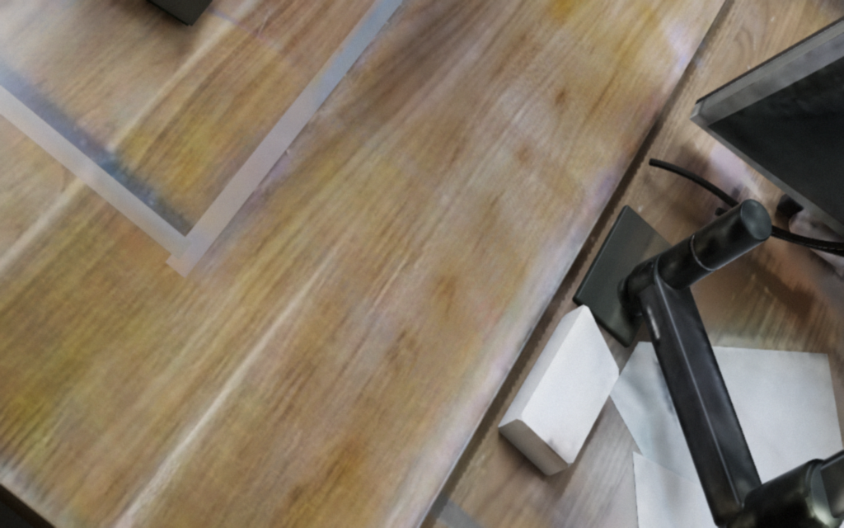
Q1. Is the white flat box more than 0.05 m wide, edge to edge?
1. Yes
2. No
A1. 1

